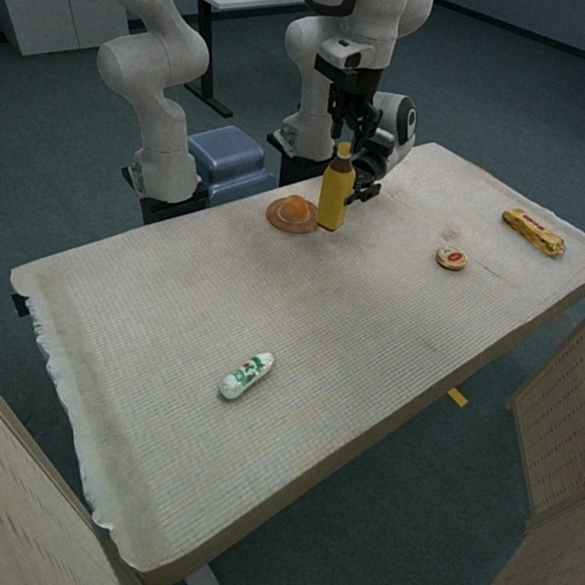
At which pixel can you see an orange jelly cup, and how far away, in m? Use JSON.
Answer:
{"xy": [291, 212], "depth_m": 1.160}

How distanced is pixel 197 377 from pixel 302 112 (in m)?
0.90

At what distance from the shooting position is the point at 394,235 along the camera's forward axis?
3.927ft

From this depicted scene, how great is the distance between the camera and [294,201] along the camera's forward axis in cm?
115.9

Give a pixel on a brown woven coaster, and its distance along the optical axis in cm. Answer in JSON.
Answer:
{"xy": [273, 206], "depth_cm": 121.9}

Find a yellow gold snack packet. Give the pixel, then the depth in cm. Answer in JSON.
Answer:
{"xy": [523, 223], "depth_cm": 123.9}

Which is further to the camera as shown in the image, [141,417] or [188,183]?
[188,183]

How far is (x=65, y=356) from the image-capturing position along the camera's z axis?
82.7cm

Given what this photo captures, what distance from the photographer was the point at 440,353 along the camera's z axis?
3.053 feet

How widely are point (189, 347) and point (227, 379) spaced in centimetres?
13.0

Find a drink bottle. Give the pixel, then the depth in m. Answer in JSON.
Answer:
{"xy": [331, 188], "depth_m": 0.952}

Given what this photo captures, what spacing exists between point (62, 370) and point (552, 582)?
3.537 feet

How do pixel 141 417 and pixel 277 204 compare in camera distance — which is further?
pixel 277 204

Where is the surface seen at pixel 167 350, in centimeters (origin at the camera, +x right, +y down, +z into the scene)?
(-24.8, 11.5, 86.1)

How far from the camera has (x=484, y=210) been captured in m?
1.33

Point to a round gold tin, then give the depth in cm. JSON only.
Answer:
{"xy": [450, 260], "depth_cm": 111.1}

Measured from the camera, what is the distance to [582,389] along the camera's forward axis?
129.1 centimetres

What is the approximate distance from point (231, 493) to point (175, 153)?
801 millimetres

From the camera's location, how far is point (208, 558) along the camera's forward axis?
718 millimetres

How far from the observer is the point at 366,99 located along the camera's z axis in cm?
80.0

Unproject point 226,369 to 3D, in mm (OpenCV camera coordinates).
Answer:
(-129, 151, 845)

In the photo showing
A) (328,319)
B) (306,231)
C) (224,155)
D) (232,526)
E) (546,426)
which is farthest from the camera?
(546,426)
